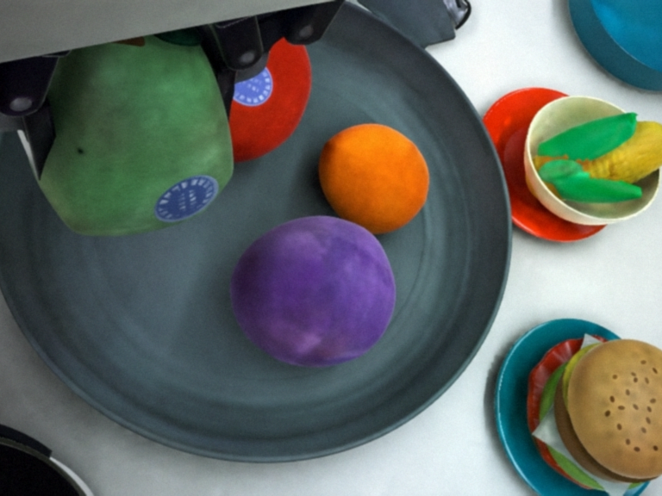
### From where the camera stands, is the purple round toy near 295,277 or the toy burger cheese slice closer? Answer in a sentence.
The purple round toy is in front.

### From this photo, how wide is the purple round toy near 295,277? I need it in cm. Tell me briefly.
Around 7.0 cm across.

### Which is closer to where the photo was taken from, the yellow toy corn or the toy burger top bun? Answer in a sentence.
It looks like the toy burger top bun is nearer.

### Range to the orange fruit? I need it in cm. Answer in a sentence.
The orange fruit sits about 32.6 cm away.

